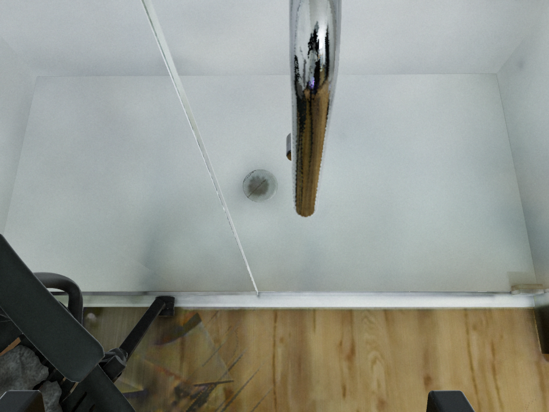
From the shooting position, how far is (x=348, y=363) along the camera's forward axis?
116.6 cm

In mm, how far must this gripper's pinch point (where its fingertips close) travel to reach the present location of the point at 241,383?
1131

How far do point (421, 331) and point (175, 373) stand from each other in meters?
0.69

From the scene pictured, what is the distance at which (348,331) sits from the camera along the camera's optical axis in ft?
3.92

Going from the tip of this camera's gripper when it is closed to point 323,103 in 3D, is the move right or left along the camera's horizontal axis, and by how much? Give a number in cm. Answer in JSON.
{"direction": "right", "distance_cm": 2.8}

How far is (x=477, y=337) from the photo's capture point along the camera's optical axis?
1.18 metres

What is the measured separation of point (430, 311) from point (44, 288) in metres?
1.01

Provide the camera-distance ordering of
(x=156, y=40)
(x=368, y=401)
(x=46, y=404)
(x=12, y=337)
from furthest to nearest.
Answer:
(x=368, y=401) → (x=12, y=337) → (x=46, y=404) → (x=156, y=40)

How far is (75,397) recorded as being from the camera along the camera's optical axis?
0.70 meters

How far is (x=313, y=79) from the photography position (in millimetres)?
157

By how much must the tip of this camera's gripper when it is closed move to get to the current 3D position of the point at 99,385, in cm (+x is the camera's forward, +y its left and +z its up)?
(58.4, 27.5, -24.4)

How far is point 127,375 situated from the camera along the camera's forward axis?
3.819ft

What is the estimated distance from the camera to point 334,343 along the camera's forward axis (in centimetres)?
118.4

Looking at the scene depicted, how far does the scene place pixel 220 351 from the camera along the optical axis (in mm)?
1181

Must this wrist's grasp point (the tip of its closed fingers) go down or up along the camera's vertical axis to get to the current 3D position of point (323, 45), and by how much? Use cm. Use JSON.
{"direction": "up", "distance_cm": 10.3}

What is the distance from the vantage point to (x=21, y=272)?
0.55 metres

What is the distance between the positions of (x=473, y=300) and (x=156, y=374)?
0.90 metres

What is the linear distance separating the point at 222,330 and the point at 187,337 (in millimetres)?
100

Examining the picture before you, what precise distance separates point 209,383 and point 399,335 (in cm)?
53.5

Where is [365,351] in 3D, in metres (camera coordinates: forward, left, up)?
(1.176, -0.251, -0.400)

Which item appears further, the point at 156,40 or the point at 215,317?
the point at 215,317

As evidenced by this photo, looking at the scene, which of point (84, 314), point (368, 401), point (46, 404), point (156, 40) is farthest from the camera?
point (84, 314)

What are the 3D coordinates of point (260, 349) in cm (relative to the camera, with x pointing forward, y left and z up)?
(118.1, 3.8, -39.6)

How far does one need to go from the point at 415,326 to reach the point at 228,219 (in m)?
0.87

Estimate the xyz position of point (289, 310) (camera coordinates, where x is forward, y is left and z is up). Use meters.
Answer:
(1.214, -0.043, -0.297)

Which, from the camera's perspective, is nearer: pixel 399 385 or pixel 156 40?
pixel 156 40
